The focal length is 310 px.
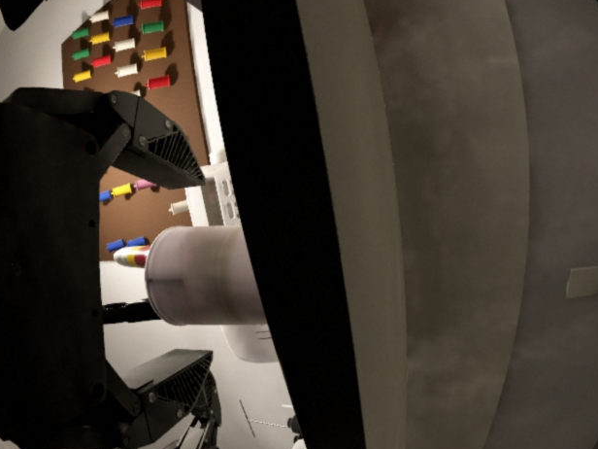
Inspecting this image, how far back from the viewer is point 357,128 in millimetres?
153

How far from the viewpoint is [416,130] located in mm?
474

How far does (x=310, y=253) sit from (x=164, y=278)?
11.9 centimetres

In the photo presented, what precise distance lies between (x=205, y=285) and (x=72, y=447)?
0.11 m

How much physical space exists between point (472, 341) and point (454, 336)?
1.72 inches

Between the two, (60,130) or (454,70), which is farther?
(454,70)

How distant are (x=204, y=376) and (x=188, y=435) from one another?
182mm

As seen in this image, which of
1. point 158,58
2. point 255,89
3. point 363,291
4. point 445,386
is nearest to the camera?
point 255,89

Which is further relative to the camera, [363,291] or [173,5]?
[173,5]

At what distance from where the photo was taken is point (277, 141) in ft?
0.29

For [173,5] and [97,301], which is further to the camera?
[173,5]

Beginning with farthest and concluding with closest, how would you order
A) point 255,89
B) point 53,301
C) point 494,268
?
point 494,268, point 255,89, point 53,301

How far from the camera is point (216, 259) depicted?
16.7 centimetres

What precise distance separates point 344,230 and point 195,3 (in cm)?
49.1

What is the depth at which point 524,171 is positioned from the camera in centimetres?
42.8

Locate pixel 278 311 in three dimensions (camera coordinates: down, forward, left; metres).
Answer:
(0.031, 0.107, 0.008)

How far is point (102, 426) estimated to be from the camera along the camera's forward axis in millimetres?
82

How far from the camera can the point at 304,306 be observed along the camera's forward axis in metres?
0.10

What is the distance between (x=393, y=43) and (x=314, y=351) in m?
0.50

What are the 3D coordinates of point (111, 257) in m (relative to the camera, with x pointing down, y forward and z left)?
(0.102, 0.939, 0.652)

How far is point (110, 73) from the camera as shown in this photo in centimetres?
73.6

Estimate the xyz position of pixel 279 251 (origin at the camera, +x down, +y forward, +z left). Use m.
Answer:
(0.009, 0.099, 0.006)

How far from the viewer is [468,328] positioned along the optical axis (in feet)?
1.80
